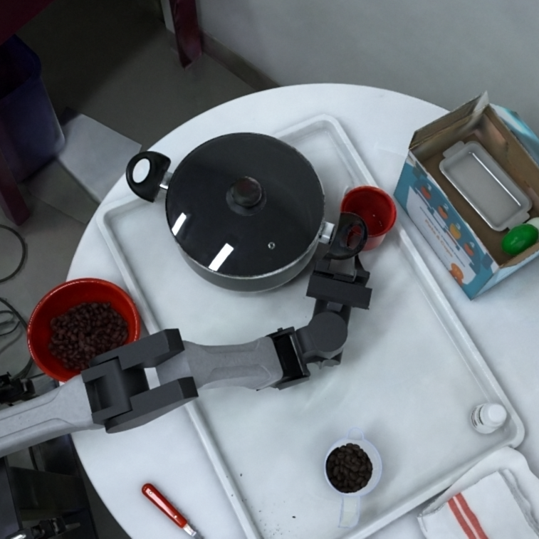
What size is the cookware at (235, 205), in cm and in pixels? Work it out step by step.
Real size ≈ 24.4 cm
Edges: (165, 205), (325, 205)
Size in pixels = 325 - 165 = 160 px
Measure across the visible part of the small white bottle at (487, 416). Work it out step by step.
Real size ≈ 4.7 cm
Edges: (484, 403), (491, 432)
Size in pixels = √((491 - 484)² + (432 - 403)²) = 30 px
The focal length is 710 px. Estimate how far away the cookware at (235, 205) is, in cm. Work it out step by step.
Depth = focal length × real size / size in pixels = 710 × 24.4 / 160 = 108.3 cm
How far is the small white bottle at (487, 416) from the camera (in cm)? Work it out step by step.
Depth = focal length × real size / size in pixels = 710 × 4.7 / 30 = 111.2 cm
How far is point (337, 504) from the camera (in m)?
1.06
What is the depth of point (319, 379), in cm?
112.1
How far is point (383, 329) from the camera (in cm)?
116.1
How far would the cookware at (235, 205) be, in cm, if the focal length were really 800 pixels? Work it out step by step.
Depth = focal length × real size / size in pixels = 800 × 24.4 / 160 = 122.0 cm
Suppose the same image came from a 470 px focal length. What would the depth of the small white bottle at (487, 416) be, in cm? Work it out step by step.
Depth = focal length × real size / size in pixels = 470 × 4.7 / 30 = 73.6 cm
